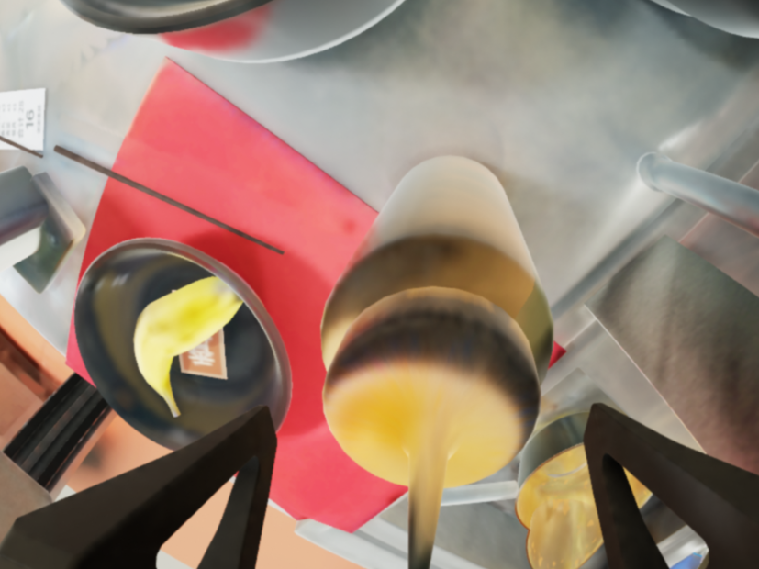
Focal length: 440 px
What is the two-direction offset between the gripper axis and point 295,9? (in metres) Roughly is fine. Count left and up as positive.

[0.05, 0.12]

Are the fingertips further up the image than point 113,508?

yes

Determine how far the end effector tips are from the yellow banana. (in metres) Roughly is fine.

0.27

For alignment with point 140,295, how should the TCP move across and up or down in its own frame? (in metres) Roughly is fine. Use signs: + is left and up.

[0.25, -0.05]

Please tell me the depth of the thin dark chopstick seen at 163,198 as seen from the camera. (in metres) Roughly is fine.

0.29

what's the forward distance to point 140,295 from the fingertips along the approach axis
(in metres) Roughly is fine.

0.21

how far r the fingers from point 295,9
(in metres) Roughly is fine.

0.16

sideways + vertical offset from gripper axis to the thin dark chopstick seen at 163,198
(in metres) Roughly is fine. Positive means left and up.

[0.21, 0.03]

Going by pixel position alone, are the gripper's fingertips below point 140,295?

yes

